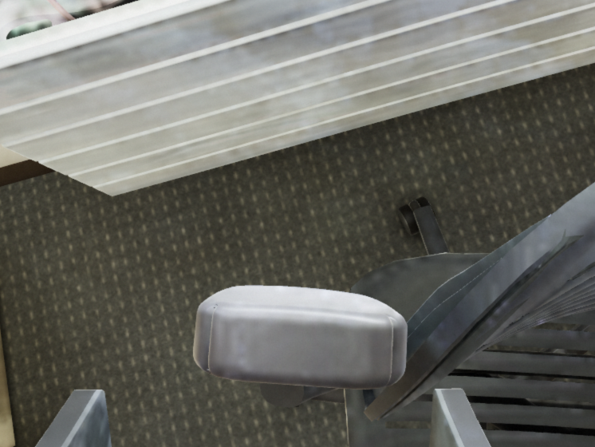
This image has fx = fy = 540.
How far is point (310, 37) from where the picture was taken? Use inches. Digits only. 21.9
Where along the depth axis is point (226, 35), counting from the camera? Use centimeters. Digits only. 50.9
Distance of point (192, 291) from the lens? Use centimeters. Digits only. 102.1
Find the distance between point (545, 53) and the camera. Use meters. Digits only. 0.773
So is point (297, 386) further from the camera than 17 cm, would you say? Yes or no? Yes
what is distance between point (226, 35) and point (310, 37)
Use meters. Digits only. 0.094
